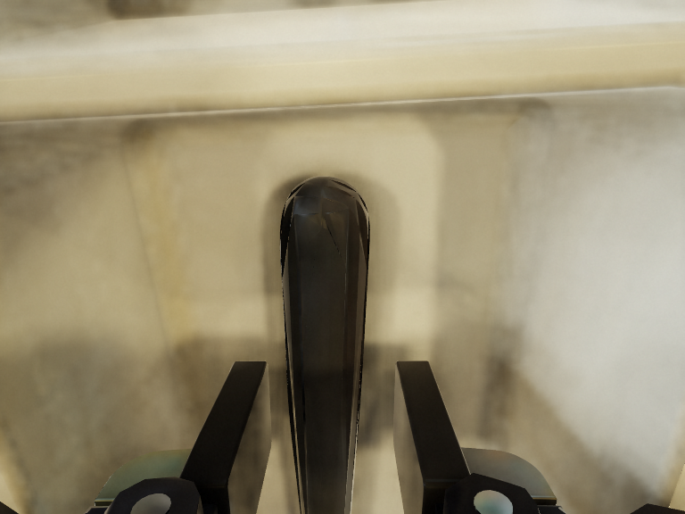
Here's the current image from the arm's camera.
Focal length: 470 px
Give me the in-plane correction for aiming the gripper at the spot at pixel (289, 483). Left 0.5 inches, then down 1.4 inches.
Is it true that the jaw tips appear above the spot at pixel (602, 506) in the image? Yes.
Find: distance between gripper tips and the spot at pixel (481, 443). 1.8 inches.
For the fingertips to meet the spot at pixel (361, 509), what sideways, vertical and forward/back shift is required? Right 0.3 inches, then down 1.8 inches, then forward 0.7 inches.
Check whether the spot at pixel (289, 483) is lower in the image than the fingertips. Yes.
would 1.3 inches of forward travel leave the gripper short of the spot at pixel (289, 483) No.
